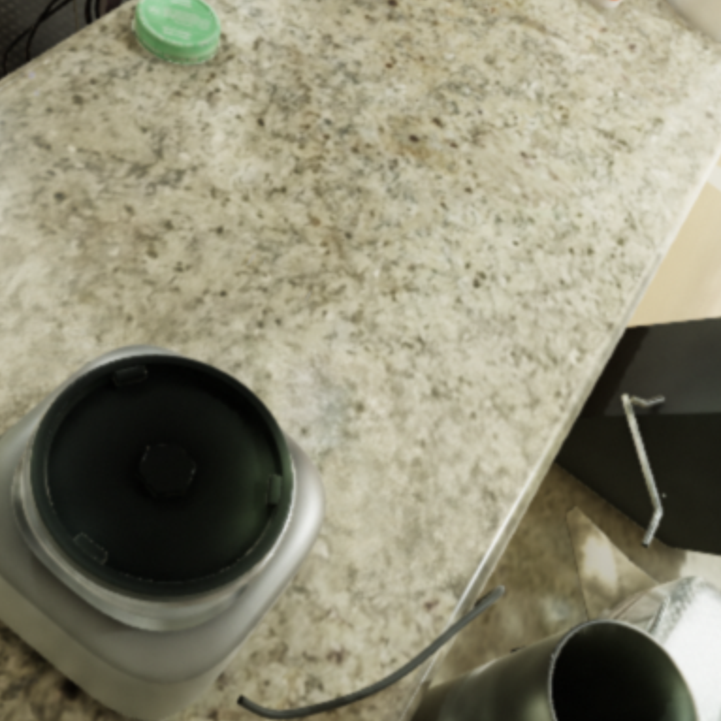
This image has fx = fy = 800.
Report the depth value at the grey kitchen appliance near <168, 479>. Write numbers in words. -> three hundred fifty-six millimetres
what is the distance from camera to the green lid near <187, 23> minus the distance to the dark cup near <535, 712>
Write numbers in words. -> two hundred eighty-nine millimetres
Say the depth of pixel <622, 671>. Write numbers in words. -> four hundred forty-five millimetres
